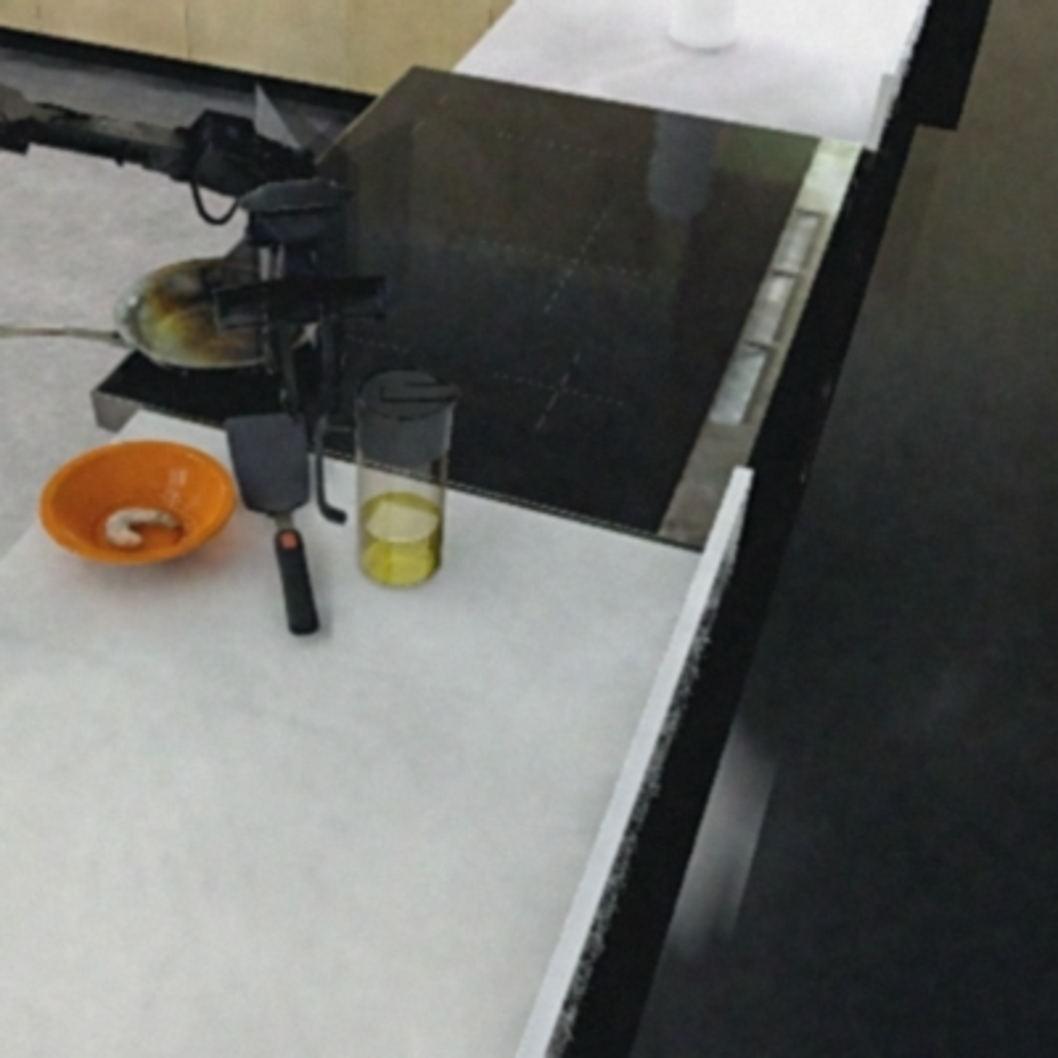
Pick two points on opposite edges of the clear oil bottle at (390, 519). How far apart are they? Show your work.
Real size ≈ 7.3 cm
Edges: (357, 519), (443, 521)
Size in pixels = √((443 − 357)² + (521 − 519)²) = 86 px
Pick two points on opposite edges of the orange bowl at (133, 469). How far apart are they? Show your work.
Real size ≈ 17.1 cm
Edges: (39, 501), (234, 501)
Size in pixels = 234 − 39 = 195 px
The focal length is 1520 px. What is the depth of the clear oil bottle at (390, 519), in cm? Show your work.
Distance from the camera = focal length × real size ÷ size in pixels = 1520 × 7.3 ÷ 86 = 129.0 cm
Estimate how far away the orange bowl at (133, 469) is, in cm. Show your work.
Distance from the camera = focal length × real size ÷ size in pixels = 1520 × 17.1 ÷ 195 = 133.3 cm
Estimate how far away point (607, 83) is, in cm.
214.1
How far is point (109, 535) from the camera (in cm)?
134.2
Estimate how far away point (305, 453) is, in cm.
142.7
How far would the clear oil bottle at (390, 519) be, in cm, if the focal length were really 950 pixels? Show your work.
Distance from the camera = focal length × real size ÷ size in pixels = 950 × 7.3 ÷ 86 = 80.6 cm
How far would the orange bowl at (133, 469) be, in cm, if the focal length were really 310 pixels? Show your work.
Distance from the camera = focal length × real size ÷ size in pixels = 310 × 17.1 ÷ 195 = 27.2 cm
